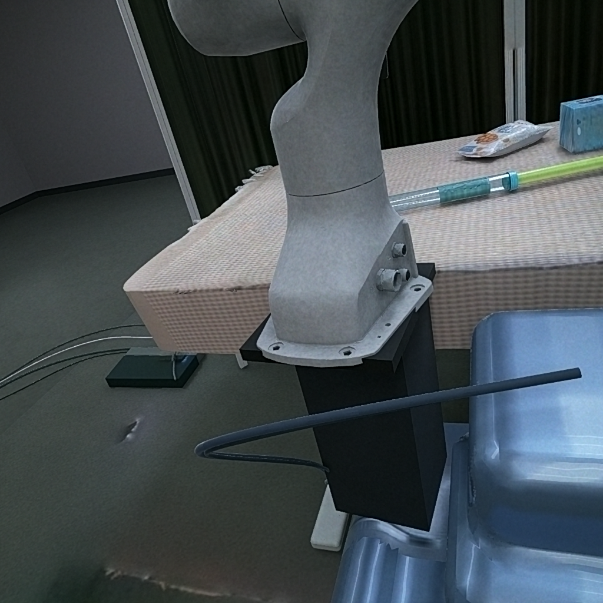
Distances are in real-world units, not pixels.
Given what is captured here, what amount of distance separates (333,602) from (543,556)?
418mm

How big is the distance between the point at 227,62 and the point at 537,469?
1.487m

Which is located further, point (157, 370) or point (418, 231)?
point (157, 370)

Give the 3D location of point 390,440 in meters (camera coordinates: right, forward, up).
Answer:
(0.111, 0.611, -0.174)

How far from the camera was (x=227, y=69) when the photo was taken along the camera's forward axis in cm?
148.7

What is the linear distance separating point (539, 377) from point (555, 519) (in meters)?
0.089

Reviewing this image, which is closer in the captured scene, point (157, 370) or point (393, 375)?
point (393, 375)

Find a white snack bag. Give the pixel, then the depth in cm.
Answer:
(517, 139), 96.8 cm

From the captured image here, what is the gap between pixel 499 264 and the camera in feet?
1.954

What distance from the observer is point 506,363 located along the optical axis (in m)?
0.386

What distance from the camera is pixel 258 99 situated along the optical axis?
156.0 cm

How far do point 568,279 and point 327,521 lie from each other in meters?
0.830

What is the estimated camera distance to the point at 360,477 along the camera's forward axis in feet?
2.205

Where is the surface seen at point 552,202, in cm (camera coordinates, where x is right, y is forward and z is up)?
(36.9, 71.8, 14.5)

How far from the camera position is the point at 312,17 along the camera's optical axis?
41.7 centimetres

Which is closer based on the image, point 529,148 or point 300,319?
point 300,319

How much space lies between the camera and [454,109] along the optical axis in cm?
151.1

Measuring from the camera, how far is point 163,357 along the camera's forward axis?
6.425ft
